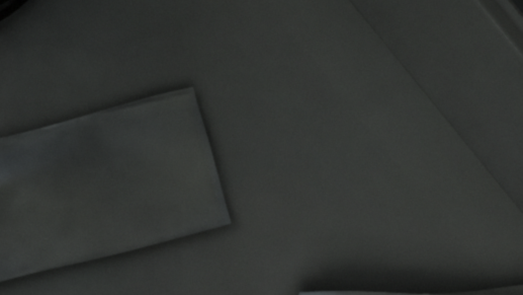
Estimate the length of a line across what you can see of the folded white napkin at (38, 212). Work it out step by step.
Actual span ≈ 8.0 cm
Opposite edges: (18, 133), (53, 268)
Apparent span = √((53 − 18)² + (268 − 133)²) = 139 px
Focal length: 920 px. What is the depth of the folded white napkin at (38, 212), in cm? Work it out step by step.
Distance = focal length × actual span ÷ apparent span = 920 × 8.0 ÷ 139 = 52.9 cm
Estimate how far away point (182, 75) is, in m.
0.553
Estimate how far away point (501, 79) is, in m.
0.503
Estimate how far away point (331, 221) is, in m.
0.553
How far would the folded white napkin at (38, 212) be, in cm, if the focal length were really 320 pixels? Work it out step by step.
Distance = focal length × actual span ÷ apparent span = 320 × 8.0 ÷ 139 = 18.4 cm
